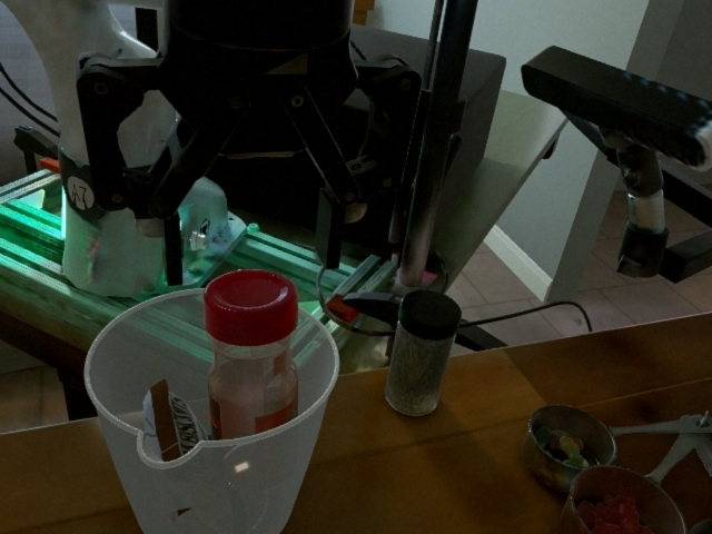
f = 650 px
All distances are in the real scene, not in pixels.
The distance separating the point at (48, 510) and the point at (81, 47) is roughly 38.0cm.
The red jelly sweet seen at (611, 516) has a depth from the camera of 43.4cm.
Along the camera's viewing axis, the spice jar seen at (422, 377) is 48.0cm out.
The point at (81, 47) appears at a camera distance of 56.4cm.
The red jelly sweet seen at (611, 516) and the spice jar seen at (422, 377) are 15.5cm apart.
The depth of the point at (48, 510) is 40.0cm.
